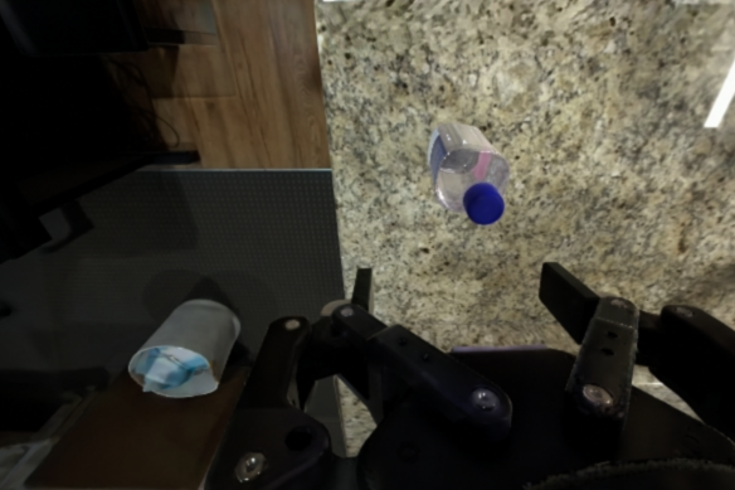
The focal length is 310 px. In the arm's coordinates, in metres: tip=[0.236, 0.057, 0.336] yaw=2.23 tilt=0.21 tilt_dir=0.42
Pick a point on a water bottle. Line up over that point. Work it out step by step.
Water bottle: at (475, 163)
Going straight down, the gripper lands at: (422, 144)
Offset right in the image ~ 0.036 m
Offset up in the image ~ 0.020 m (measured in the arm's xy plane; from this camera angle, the point appears below the landing spot)
Image right, in the arm's axes = (cos(yaw), sin(yaw)) = (cos(2.23), sin(2.23)) = (-0.612, 0.790)
Image up, in the arm's axes = (-sin(yaw), cos(yaw)) = (-0.790, -0.612)
Move = offset right * image right + offset up * image up = 0.036 * (-0.612, 0.790) + 0.020 * (-0.790, -0.612) = (-0.038, 0.016) m
New position = tip + move = (0.236, 0.057) + (-0.038, 0.016) = (0.198, 0.073) m
Distance to move = sqrt((-0.038)**2 + 0.016**2) = 0.041 m
Already lined up (within 0.02 m)? 0.041 >= 0.02, so no
